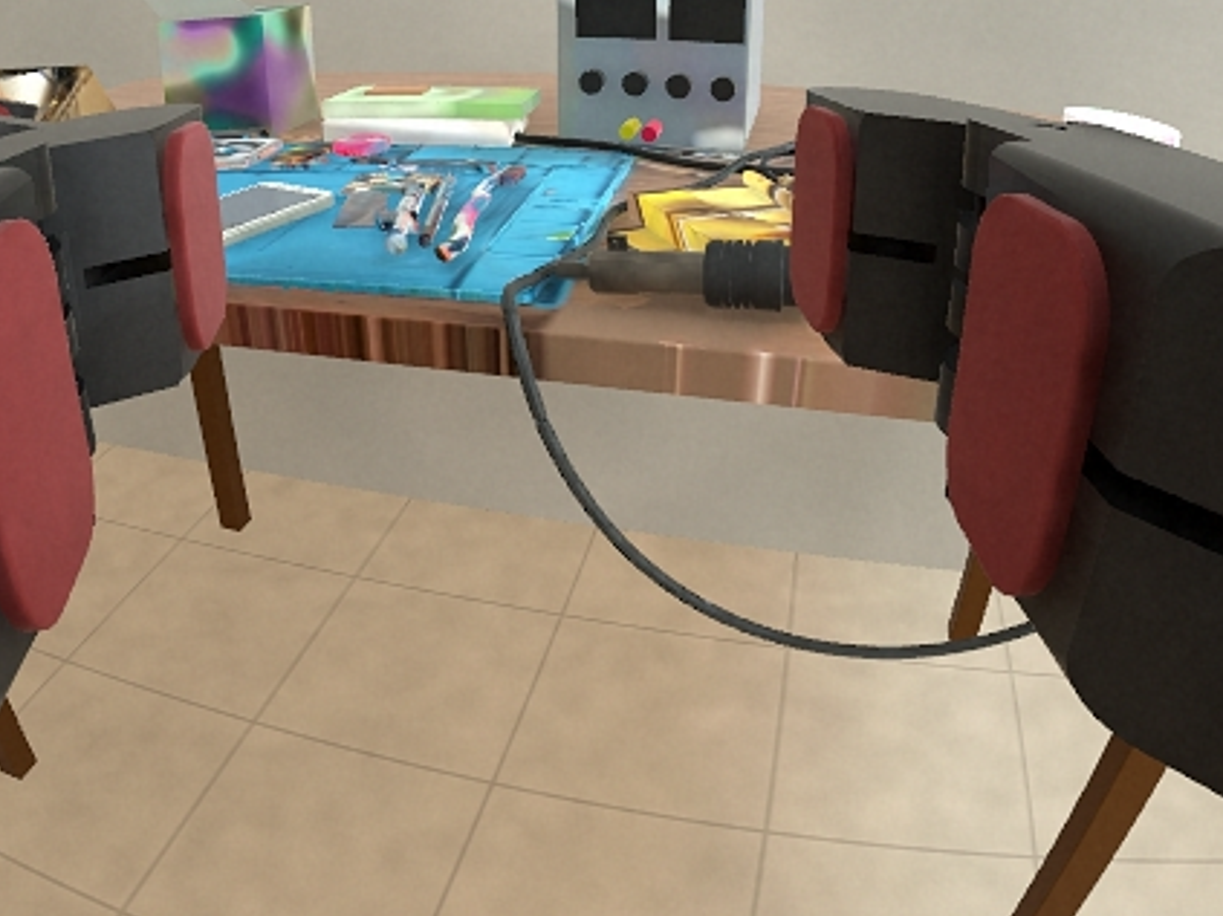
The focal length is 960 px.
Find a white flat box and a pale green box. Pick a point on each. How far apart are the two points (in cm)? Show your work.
White flat box: at (472, 131), depth ≈ 75.6 cm
Pale green box: at (423, 105), depth ≈ 76.2 cm
Offset across the image ≈ 4.7 cm
Depth offset = 76.2 − 75.6 = 0.6 cm
Distance = √(offset across the image² + depth offset²) = √(4.7² + 0.6²) = 4.7 cm
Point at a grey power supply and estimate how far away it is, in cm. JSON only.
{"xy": [675, 65], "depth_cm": 72.8}
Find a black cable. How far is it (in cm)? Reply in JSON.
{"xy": [975, 645], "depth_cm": 41.8}
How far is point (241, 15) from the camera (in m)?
0.793
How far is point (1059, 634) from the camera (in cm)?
7.0
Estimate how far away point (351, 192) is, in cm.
62.3
